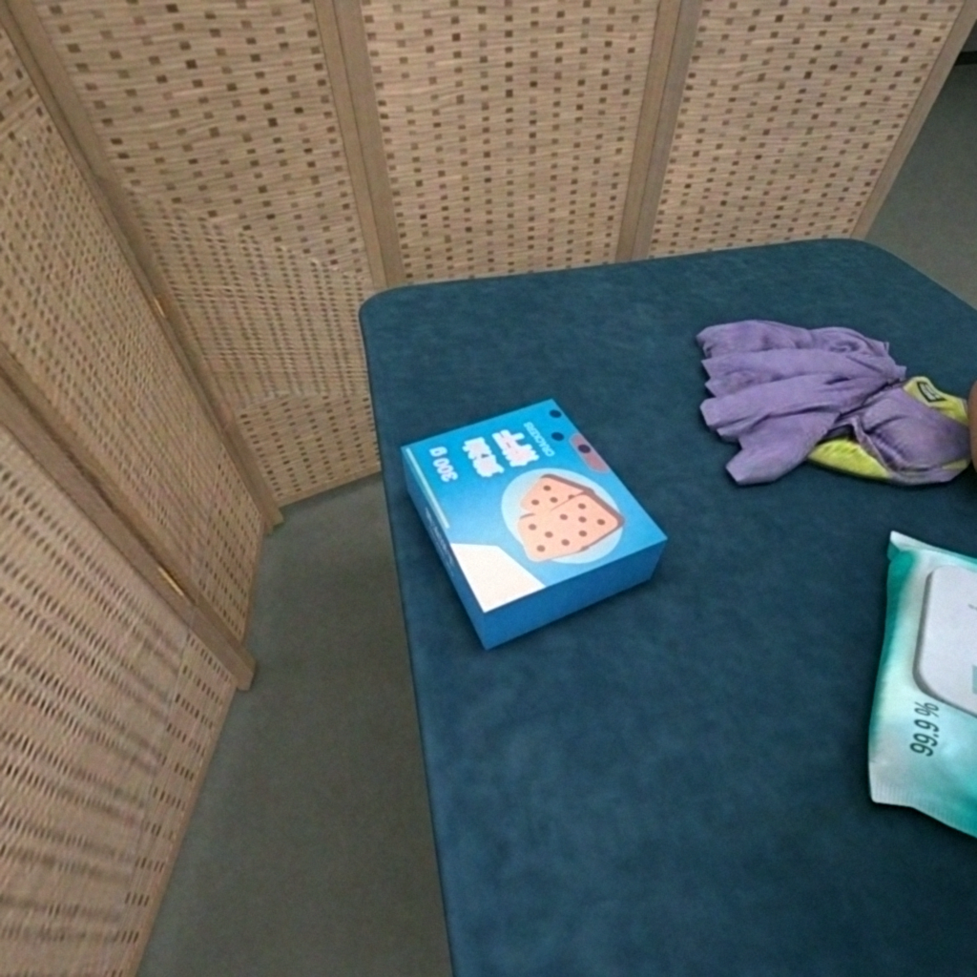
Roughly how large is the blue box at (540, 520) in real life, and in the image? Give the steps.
True size ≈ 16.8 cm
Edge pixels: (495, 417), (579, 609)
Apparent size = √((579 - 495)² + (609 - 417)²) = 210 px
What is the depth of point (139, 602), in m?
0.771
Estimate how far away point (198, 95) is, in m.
0.751
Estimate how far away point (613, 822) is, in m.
0.318
